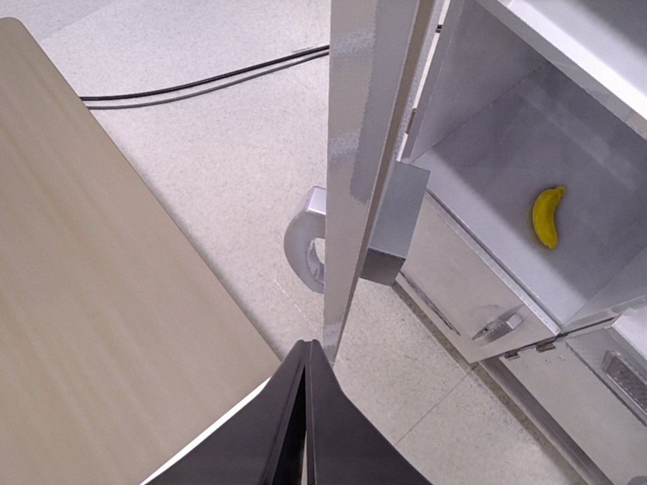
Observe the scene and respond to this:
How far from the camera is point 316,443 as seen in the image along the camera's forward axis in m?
0.063

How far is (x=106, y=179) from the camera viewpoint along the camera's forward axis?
1.772 ft

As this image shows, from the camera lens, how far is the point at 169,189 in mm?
922

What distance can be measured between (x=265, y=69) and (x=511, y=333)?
0.786 meters

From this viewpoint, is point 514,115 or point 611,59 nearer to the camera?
point 611,59

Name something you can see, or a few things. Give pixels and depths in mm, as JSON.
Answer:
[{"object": "yellow banana", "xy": [542, 223], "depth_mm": 463}]

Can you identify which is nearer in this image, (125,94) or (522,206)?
(522,206)

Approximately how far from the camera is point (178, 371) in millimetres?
465

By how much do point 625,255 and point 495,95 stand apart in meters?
0.221

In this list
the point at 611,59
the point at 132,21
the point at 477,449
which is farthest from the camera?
the point at 132,21

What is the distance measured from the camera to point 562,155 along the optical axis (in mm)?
510

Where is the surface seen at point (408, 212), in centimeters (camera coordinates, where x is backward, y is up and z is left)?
(-34.4, 2.3, -6.4)

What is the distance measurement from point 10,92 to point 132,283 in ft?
1.036

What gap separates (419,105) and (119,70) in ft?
2.822

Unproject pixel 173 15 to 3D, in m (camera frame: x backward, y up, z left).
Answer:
(-1.082, 0.539, 0.356)

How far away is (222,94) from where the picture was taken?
100.3 centimetres

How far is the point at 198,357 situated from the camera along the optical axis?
1.541 ft

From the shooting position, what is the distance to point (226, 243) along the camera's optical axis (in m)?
0.882
